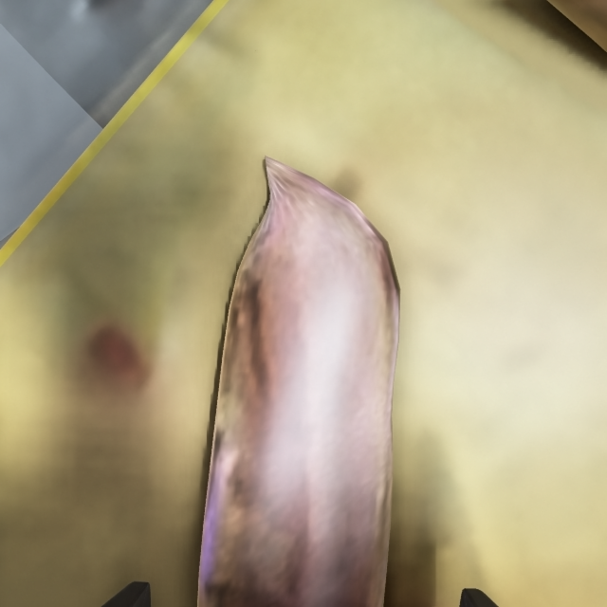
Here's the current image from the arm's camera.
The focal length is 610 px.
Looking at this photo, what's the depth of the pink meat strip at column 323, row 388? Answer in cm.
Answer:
Somewhere near 10.7 cm.
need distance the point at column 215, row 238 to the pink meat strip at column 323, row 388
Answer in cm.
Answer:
Best guess: 3.6 cm.
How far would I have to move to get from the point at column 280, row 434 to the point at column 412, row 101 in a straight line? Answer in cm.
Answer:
I get 6.6 cm.
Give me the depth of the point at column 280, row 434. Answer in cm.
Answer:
Roughly 10.6 cm from the viewpoint.
